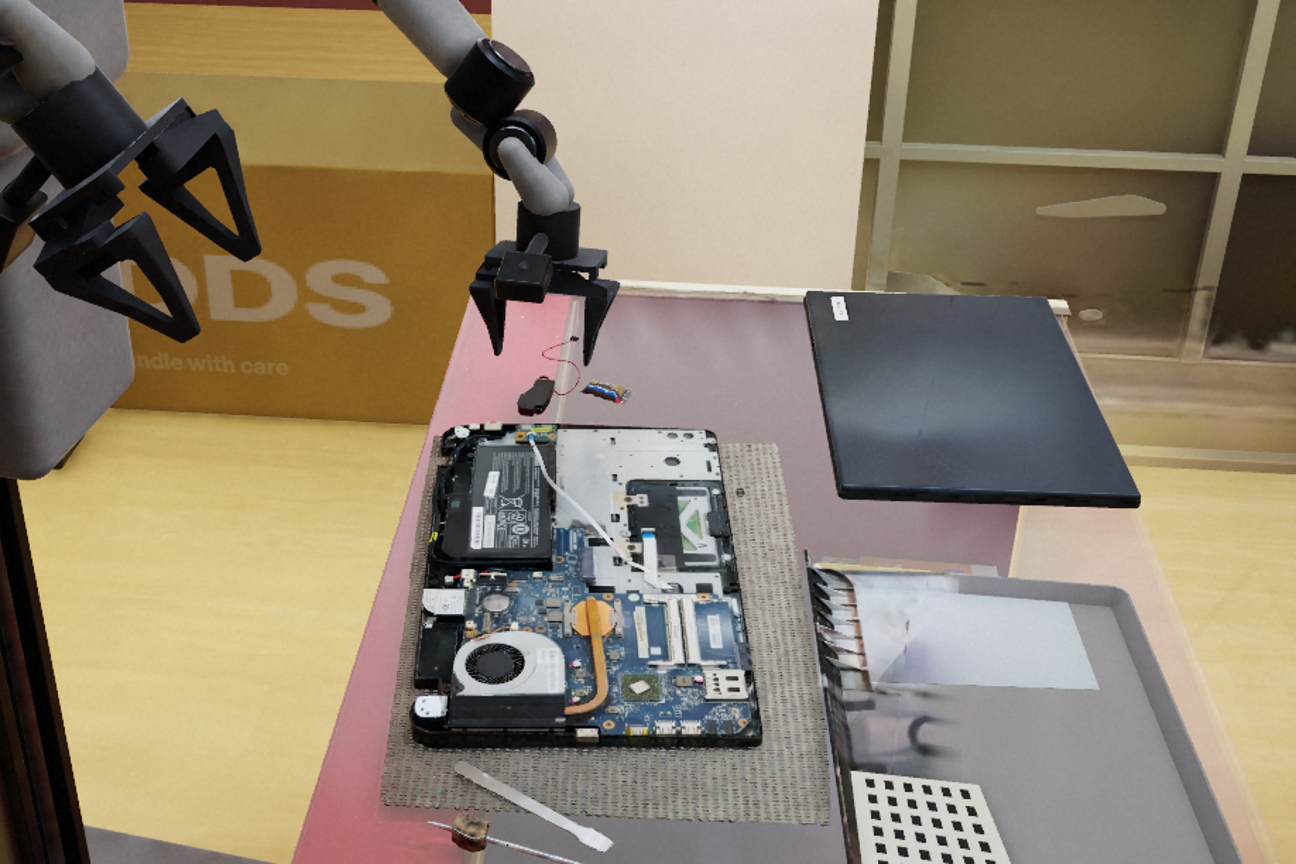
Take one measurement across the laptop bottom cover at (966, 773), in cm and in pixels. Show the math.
Actual size ≈ 25.0 cm
Edges: (837, 791), (1191, 742)
Size in pixels = √((1191 − 837)² + (791 − 742)²) = 357 px
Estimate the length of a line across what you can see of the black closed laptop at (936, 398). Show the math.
Actual size ≈ 24.7 cm
Edges: (820, 395), (1096, 403)
Size in pixels = √((1096 − 820)² + (403 − 395)²) = 276 px
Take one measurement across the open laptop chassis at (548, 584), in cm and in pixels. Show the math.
Actual size ≈ 24.4 cm
Edges: (423, 584), (739, 584)
Size in pixels = 739 − 423 = 316 px
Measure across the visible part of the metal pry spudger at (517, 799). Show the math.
Actual size ≈ 12.0 cm
Edges: (454, 767), (609, 847)
Size in pixels = √((609 − 454)² + (847 − 767)²) = 174 px
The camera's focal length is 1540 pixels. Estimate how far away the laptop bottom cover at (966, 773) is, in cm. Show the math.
Distance = focal length × actual size / size in pixels = 1540 × 25.0 / 357 = 107.8 cm
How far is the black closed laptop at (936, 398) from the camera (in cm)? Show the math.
Distance = focal length × actual size / size in pixels = 1540 × 24.7 / 276 = 137.8 cm
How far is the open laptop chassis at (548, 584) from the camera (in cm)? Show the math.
Distance = focal length × actual size / size in pixels = 1540 × 24.4 / 316 = 118.9 cm
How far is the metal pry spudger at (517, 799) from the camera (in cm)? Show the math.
Distance = focal length × actual size / size in pixels = 1540 × 12.0 / 174 = 106.2 cm
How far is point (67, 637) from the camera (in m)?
2.434
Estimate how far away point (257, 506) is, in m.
2.747
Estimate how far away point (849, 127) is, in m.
2.624
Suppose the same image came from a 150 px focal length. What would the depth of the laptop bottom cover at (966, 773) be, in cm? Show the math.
Distance = focal length × actual size / size in pixels = 150 × 25.0 / 357 = 10.5 cm
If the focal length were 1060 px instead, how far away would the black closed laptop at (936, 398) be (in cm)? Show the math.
Distance = focal length × actual size / size in pixels = 1060 × 24.7 / 276 = 94.9 cm
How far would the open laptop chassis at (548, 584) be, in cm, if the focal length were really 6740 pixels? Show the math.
Distance = focal length × actual size / size in pixels = 6740 × 24.4 / 316 = 520.4 cm
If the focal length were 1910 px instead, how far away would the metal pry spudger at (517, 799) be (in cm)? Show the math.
Distance = focal length × actual size / size in pixels = 1910 × 12.0 / 174 = 131.7 cm
